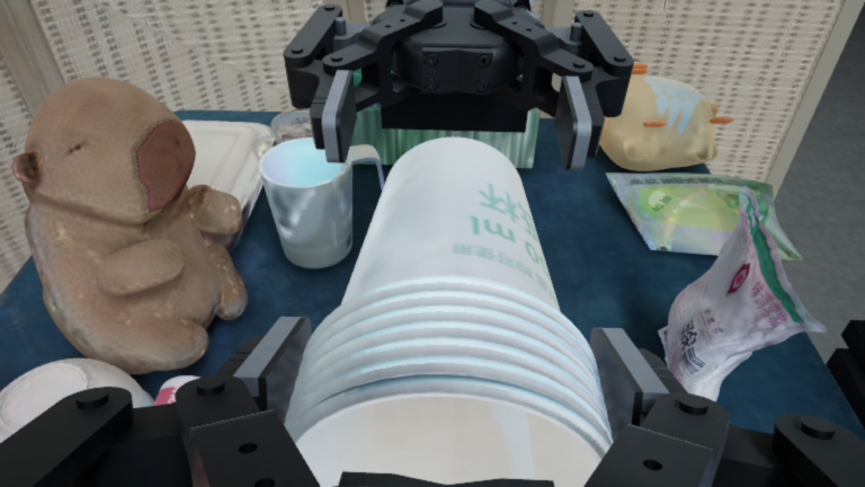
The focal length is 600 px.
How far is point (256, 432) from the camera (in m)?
0.086
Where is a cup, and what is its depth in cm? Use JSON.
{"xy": [300, 219], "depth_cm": 51.4}
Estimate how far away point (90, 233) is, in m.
0.389
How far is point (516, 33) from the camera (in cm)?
26.2
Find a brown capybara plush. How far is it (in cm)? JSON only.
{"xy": [96, 283], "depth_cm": 40.0}
